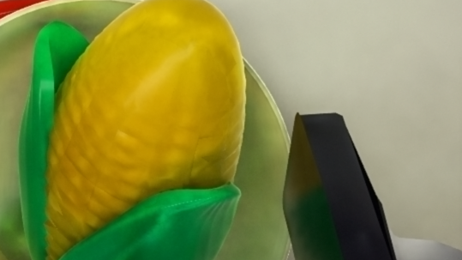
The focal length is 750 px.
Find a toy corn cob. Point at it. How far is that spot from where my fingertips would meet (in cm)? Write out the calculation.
Where the fingertips would meet: at (134, 144), depth ≈ 12.9 cm
Toy corn cob: at (135, 184), depth ≈ 13.3 cm
Forward = object depth − fingertip depth = 13.3 − 12.9 = 0.4 cm
Right of the fingertips ≈ 0.0 cm
Down from the fingertips ≈ 0.8 cm
Distance = √(forward² + right² + down²) = √(0.4² + 0.0² + 0.8²) = 0.9 cm
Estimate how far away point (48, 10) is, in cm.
15.2
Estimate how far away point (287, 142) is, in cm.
15.3
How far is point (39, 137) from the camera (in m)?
0.144
